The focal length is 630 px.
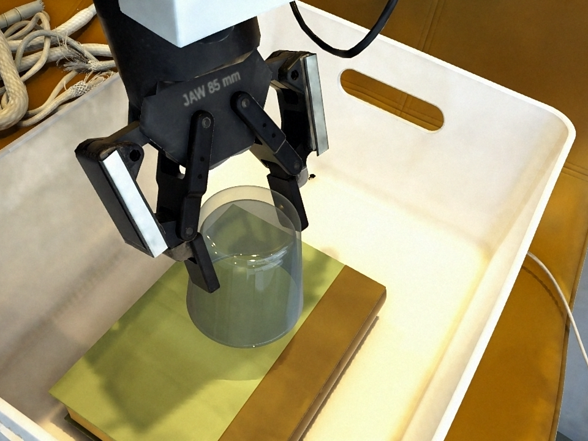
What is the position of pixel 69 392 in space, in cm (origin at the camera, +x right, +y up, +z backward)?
(-14.2, -10.9, -40.4)

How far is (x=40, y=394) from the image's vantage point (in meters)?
0.44

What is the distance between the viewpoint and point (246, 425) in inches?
15.76

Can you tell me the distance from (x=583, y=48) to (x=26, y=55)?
0.59 metres

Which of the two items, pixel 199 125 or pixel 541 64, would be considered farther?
pixel 541 64

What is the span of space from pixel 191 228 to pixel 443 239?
0.31 m

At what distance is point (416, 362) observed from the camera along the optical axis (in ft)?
1.59

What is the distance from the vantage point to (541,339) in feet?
1.66

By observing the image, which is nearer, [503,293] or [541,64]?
[503,293]

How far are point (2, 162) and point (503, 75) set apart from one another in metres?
0.45

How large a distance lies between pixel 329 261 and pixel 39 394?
0.23m

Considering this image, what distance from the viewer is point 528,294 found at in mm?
537

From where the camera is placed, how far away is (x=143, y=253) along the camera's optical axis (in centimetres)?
52.7

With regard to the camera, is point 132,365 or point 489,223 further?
point 489,223

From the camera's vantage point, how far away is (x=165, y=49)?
0.931 ft

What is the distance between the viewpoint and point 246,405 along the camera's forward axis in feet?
1.34

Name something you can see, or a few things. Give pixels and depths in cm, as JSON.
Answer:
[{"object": "medium white cord", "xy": [94, 63], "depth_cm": 71.0}, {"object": "white cable", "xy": [558, 288], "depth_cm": 52.5}, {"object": "short white cord", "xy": [65, 97], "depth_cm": 66.3}]

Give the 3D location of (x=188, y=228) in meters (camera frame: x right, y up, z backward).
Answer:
(-0.055, -0.004, -0.331)
